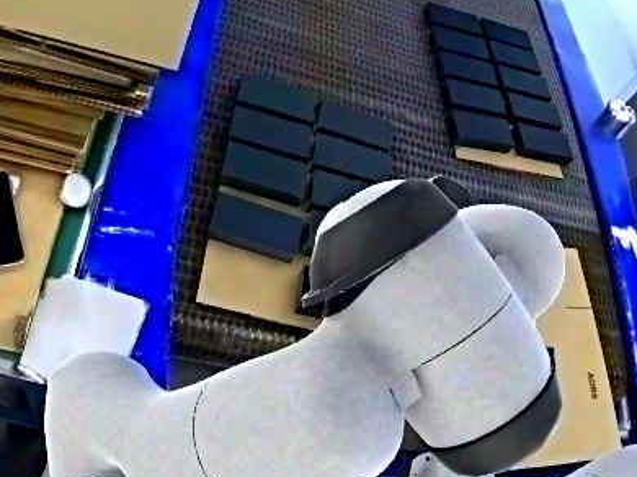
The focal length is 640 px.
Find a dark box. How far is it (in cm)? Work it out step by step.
Location: (265, 178)
Edges: (222, 161), (305, 186)
Size in pixels = √((305 − 222)² + (186 − 161)²) = 87 px
Real size ≈ 15.5 cm
Depth = focal length × real size / size in pixels = 640 × 15.5 / 87 = 114.0 cm
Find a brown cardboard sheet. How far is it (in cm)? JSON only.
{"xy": [131, 22], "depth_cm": 94.5}
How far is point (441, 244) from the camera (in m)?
0.381
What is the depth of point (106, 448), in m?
0.432
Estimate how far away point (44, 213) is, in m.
0.977
